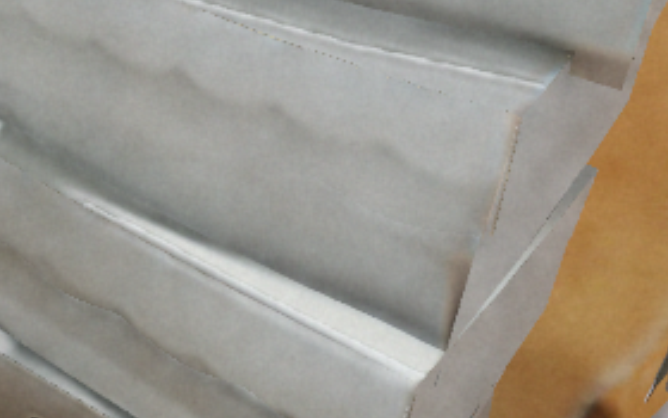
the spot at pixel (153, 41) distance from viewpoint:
10.3in.
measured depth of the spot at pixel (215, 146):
10.6in.
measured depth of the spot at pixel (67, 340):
12.7in.
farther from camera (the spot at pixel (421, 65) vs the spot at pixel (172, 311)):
The spot at pixel (172, 311).
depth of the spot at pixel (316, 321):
10.4in.
